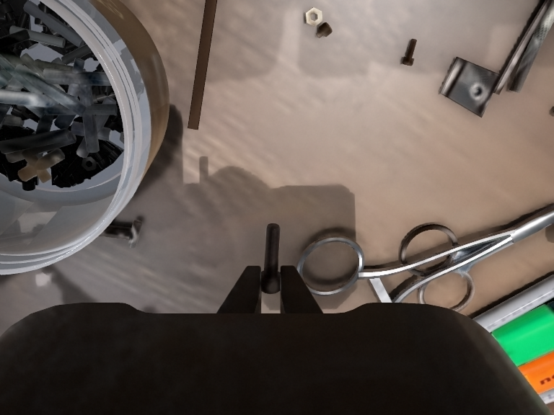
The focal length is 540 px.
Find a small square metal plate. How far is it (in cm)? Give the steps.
Location: (464, 74)
Endpoints: (460, 105), (479, 65)
Apparent size = √((479 - 460)² + (105 - 65)²) = 44 px
True size ≈ 1.9 cm
Depth = focal length × true size / apparent size = 540 × 1.9 / 44 = 23.3 cm
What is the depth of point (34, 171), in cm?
22.6
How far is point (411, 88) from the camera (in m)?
0.246
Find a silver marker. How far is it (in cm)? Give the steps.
Location: (521, 304)
Endpoints: (512, 296), (522, 314)
Apparent size = √((522 - 512)² + (314 - 296)²) = 21 px
True size ≈ 1.0 cm
Depth = focal length × true size / apparent size = 540 × 1.0 / 21 = 25.7 cm
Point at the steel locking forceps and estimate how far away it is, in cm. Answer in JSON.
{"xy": [544, 219], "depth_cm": 26.5}
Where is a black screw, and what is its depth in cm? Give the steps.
Location: (269, 272)
Endpoints: (270, 223), (270, 293)
Apparent size = 293 - 223 = 70 px
True size ≈ 2.0 cm
Depth = focal length × true size / apparent size = 540 × 2.0 / 70 = 15.4 cm
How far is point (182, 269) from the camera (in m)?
0.270
